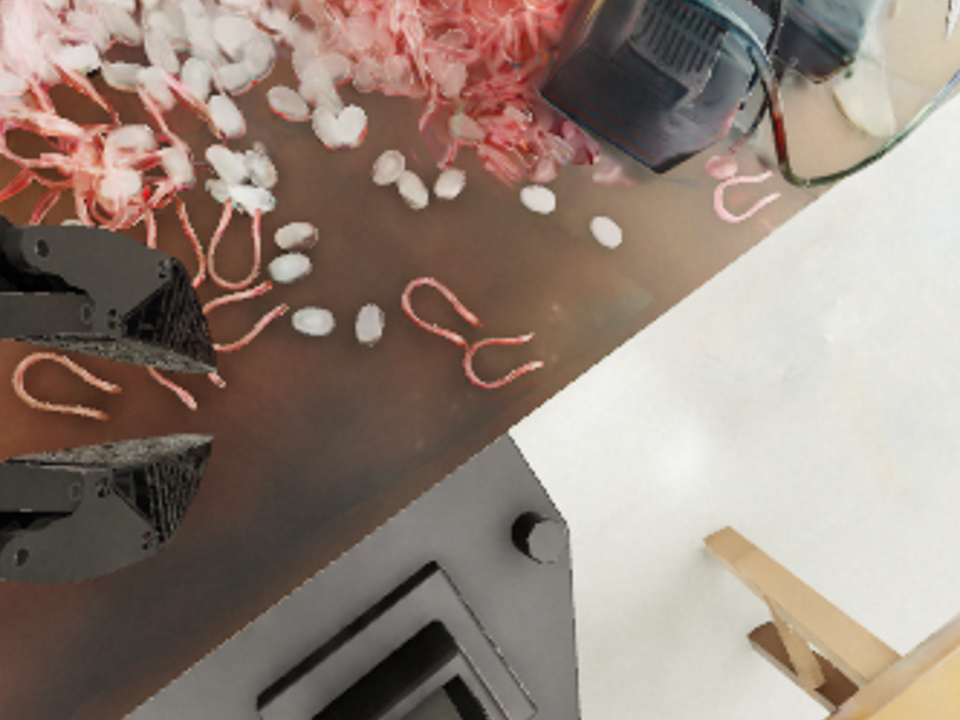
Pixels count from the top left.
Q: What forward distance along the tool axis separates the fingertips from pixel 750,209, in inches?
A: About 5.0 inches, forward only.
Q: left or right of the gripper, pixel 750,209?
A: Should be right.
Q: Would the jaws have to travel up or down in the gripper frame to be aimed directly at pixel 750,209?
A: Shift up.
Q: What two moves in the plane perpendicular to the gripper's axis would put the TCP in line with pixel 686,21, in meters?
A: Shift 0.184 meters right and 0.158 meters up.
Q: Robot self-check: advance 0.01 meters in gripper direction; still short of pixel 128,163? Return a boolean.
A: true
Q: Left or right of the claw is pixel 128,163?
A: Left.
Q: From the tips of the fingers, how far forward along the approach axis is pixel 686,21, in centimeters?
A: Around 4.7 centimeters to go.
